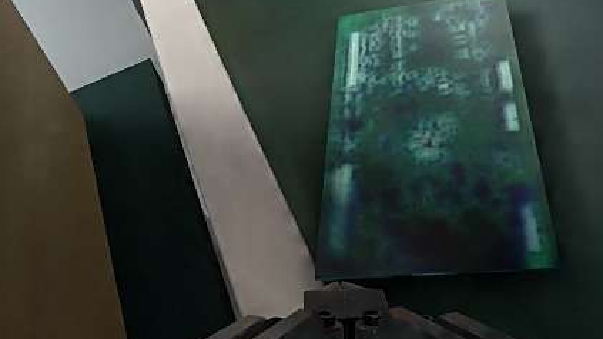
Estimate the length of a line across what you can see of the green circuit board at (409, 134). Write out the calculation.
Actual span ≈ 9.9 cm
Opposite edges: (327, 138), (532, 129)
Span in the image = √((532 - 327)² + (138 - 129)²) = 205 px
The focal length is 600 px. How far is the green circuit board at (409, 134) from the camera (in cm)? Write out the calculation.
Depth = focal length × actual span / span in the image = 600 × 9.9 / 205 = 29.0 cm
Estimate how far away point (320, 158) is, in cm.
32.2
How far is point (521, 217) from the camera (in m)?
0.25
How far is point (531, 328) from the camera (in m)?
0.23
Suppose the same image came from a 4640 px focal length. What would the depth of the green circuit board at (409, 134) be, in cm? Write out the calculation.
Depth = focal length × actual span / span in the image = 4640 × 9.9 / 205 = 224.1 cm
